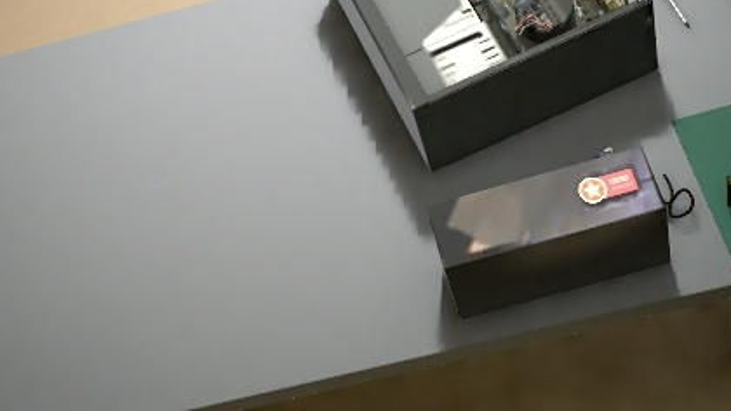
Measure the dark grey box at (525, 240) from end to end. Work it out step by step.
True span ≈ 30.0 cm
Edge pixels: (442, 264), (664, 201)
Span in the image = √((664 - 442)² + (264 - 201)²) = 231 px
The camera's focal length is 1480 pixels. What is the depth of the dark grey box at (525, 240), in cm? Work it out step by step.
Distance = focal length × true span / span in the image = 1480 × 30.0 / 231 = 192.2 cm
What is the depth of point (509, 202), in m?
1.989
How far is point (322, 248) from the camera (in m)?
2.200
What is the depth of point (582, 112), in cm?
222.6
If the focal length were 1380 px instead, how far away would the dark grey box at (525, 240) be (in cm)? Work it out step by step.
Distance = focal length × true span / span in the image = 1380 × 30.0 / 231 = 179.2 cm
